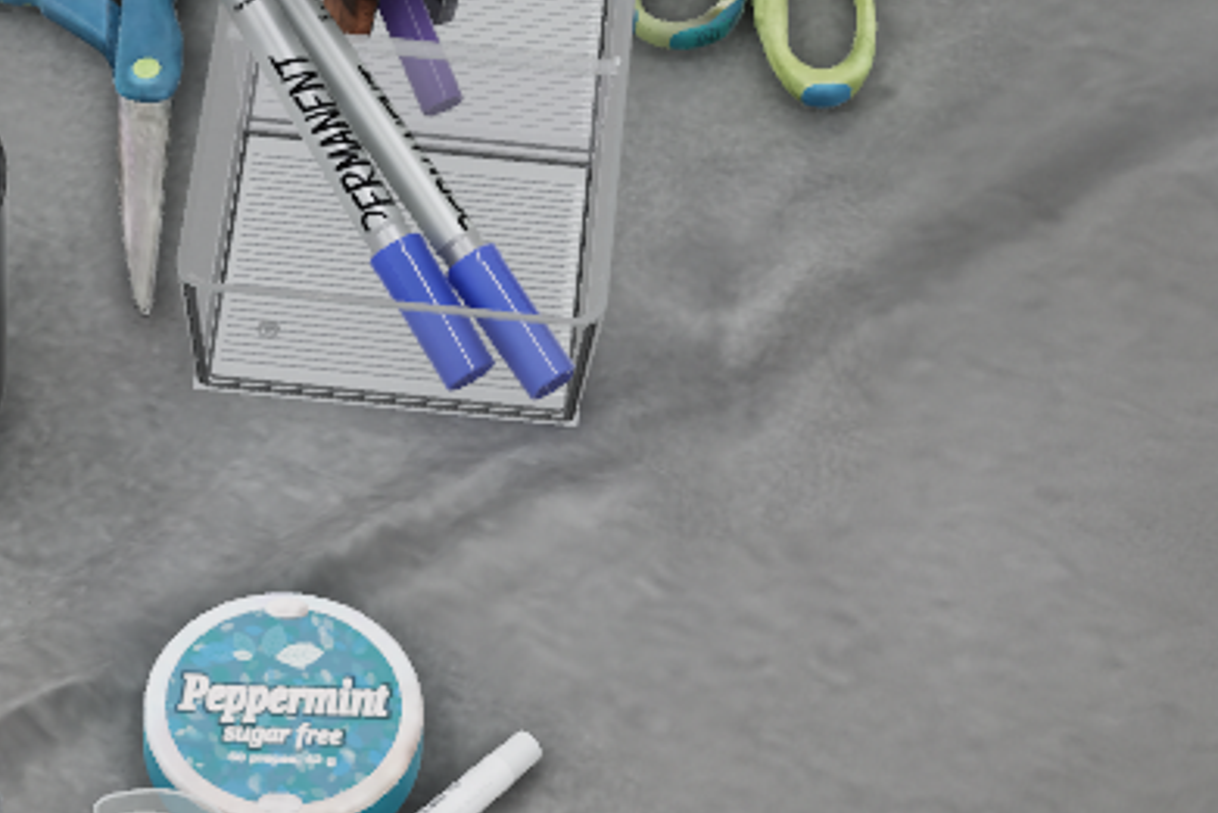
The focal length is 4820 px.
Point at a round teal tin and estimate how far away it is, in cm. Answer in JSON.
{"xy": [247, 671], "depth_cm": 135.6}
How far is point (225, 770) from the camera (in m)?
1.334
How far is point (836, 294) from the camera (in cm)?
147.5
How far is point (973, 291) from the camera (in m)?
1.483
